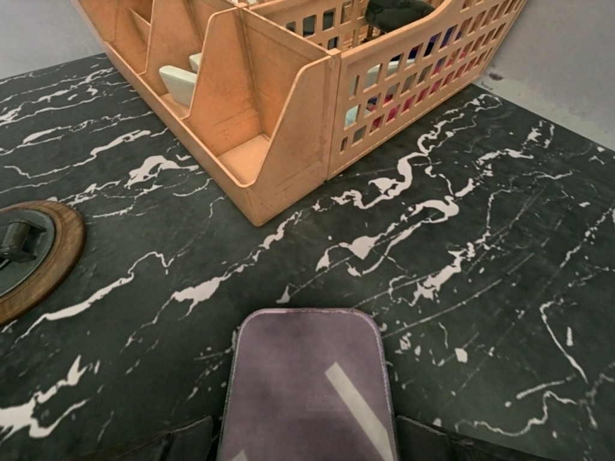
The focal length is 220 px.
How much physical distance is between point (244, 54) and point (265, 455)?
0.23 m

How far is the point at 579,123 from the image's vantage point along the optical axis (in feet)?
0.74

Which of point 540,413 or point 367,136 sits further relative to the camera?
point 367,136

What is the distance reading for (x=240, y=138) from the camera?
0.20m

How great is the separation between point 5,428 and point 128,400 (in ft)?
0.18

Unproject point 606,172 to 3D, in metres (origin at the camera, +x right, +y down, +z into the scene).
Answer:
(0.256, -0.050, 0.188)

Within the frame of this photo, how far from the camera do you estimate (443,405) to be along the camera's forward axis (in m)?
0.11

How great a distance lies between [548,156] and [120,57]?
0.40 meters

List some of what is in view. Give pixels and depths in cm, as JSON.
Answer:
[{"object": "orange organizer tray", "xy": [296, 89], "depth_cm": 10.2}]

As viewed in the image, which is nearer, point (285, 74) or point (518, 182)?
point (285, 74)

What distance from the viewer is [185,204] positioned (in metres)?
0.17

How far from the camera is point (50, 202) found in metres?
0.16

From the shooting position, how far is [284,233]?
0.16m

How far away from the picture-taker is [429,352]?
0.398ft

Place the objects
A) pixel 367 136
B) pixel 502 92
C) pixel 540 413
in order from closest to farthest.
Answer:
1. pixel 540 413
2. pixel 367 136
3. pixel 502 92

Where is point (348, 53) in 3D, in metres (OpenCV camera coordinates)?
(0.020, -0.087, 0.109)

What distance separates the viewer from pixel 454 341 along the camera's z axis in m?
0.12

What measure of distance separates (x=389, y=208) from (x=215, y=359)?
0.495ft
